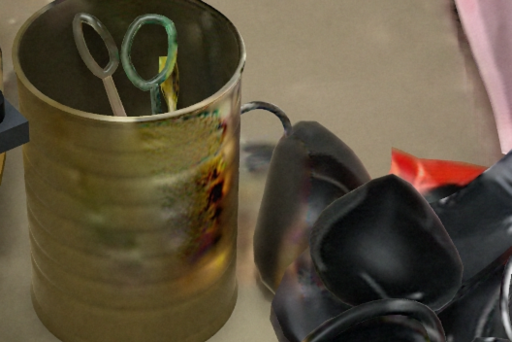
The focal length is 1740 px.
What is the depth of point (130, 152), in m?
0.868
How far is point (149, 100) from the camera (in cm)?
98.9
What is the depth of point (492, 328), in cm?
91.7
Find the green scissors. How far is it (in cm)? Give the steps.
Location: (145, 18)
Edge pixels: (120, 55), (172, 69)
Size in the image = sqrt((172 - 120)^2 + (69 - 55)^2) = 54 px
Actual size: about 2.9 cm
Distance from the camera = focal length * actual size / size in the image = 1740 * 2.9 / 54 = 93.4 cm
